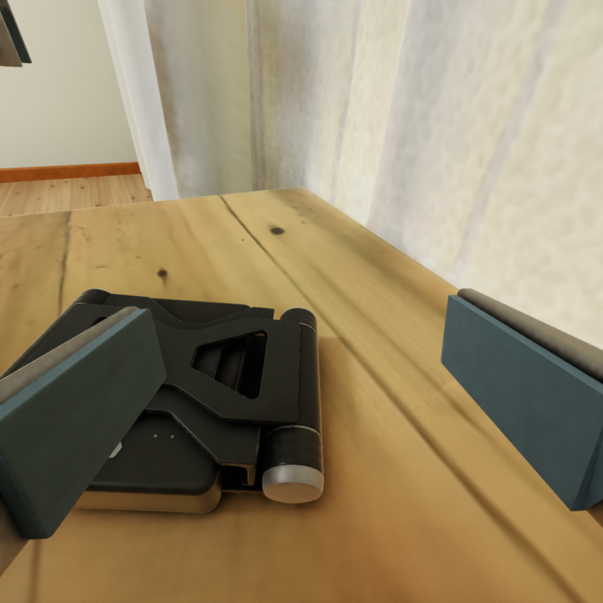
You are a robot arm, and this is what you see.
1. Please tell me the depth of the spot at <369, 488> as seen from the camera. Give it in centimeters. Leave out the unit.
11.7
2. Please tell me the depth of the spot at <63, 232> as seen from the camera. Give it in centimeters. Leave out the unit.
25.4
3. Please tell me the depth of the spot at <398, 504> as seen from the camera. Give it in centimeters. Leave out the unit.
11.4
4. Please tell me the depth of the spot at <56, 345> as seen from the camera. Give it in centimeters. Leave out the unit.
12.0
